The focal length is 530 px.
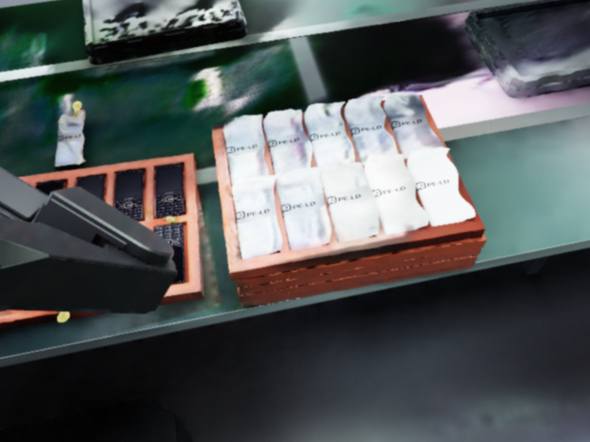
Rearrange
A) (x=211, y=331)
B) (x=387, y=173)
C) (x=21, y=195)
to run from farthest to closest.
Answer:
(x=211, y=331) > (x=387, y=173) > (x=21, y=195)

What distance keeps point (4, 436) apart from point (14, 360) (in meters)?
0.557

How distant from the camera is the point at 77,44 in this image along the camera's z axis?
136.5cm

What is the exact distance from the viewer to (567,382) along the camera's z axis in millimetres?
1566

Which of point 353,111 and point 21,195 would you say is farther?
point 353,111

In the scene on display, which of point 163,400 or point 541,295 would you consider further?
point 541,295

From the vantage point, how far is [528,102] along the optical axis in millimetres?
1189

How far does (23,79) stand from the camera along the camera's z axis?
129.5 centimetres

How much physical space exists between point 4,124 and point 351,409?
3.840ft

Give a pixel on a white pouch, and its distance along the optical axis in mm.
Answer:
(259,221), 863 mm

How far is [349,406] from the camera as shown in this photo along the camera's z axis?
1.550 metres

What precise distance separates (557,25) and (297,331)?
1118mm

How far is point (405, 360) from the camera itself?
5.323 ft

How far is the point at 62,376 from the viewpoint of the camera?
1.635 m

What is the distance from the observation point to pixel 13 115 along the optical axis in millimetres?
1221

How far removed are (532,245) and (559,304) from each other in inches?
34.75

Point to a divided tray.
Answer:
[189,293]

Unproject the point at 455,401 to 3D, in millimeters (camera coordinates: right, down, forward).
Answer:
(469, 528, 1546)

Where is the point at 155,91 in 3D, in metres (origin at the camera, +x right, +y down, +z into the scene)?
(-0.327, -0.303, 1.252)
